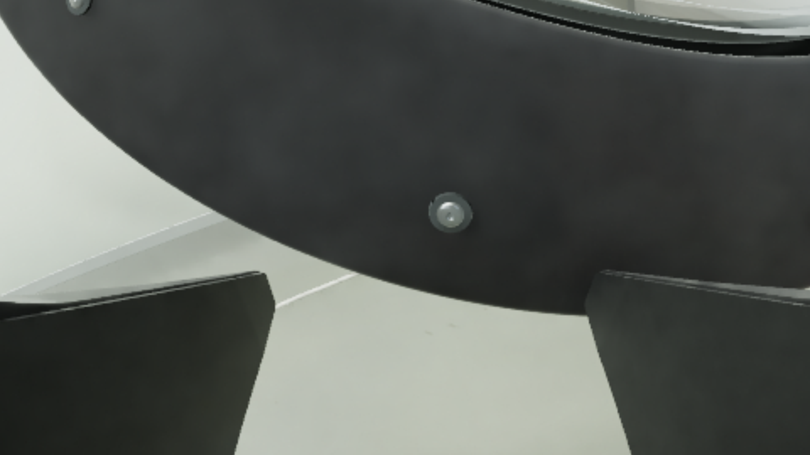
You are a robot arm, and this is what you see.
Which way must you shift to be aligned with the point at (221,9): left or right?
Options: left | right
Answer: left
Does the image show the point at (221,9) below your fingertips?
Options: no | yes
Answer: no
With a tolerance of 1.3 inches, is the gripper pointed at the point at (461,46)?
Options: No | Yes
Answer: No
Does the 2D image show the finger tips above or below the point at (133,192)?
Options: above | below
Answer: below
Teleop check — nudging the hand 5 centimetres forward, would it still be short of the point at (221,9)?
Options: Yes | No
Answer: No
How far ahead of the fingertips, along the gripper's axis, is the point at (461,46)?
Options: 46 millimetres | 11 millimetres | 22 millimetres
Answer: 22 millimetres
